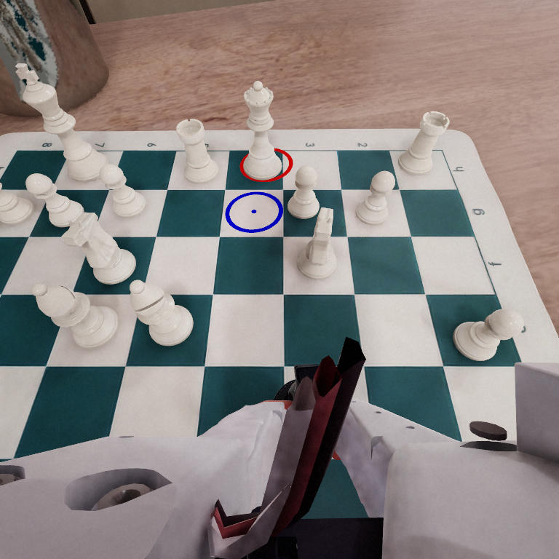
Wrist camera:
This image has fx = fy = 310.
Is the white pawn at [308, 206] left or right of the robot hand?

right

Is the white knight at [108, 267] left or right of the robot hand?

left

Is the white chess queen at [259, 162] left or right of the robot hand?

left

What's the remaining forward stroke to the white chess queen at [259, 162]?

4.0 inches

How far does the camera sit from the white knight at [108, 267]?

6.4 inches

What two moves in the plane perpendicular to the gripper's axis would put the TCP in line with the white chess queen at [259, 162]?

left: 0.5 inches and up: 4.7 inches

